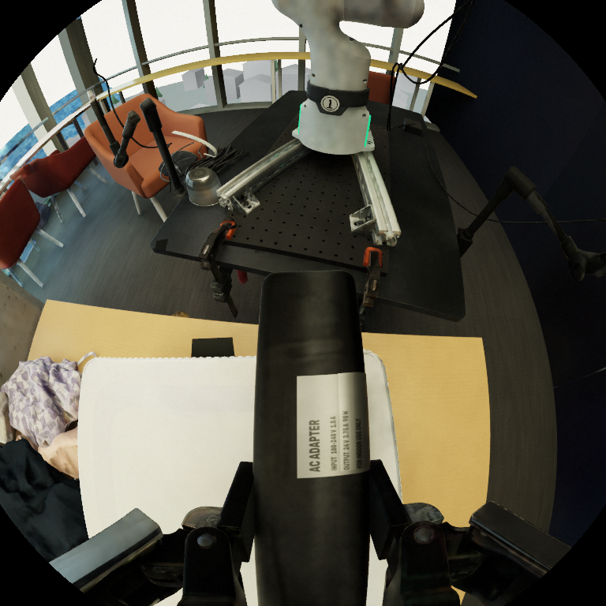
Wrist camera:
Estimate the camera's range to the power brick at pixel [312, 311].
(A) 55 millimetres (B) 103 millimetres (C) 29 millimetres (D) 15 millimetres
(B)

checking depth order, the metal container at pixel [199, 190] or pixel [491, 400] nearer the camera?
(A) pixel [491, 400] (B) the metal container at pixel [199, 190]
(B)

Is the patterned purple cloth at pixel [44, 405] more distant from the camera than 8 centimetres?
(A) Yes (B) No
(A)

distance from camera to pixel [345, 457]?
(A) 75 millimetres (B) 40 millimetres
(A)

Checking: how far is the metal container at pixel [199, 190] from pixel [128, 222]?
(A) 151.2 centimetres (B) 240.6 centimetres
(A)

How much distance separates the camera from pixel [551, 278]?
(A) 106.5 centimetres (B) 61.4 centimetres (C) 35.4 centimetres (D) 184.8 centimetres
(A)

